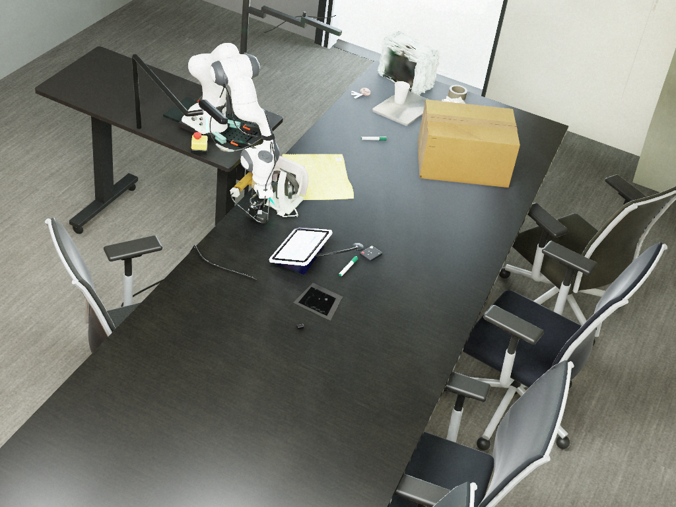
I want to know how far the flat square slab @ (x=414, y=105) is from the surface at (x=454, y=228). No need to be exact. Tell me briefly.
Looks like 1.0m.
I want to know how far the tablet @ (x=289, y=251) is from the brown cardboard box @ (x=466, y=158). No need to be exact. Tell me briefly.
Looks like 1.1m.
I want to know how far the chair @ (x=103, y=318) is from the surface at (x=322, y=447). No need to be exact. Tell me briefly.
Looks like 1.1m.
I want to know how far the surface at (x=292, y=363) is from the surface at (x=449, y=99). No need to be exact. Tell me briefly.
Looks like 2.1m.
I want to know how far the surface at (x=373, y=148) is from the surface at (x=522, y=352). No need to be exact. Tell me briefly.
Looks like 1.3m.
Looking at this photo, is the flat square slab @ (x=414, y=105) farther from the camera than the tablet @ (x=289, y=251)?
yes
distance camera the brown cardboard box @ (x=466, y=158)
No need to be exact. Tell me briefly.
5.1m from the camera.
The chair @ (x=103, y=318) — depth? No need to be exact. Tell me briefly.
Roughly 4.1m from the viewpoint.
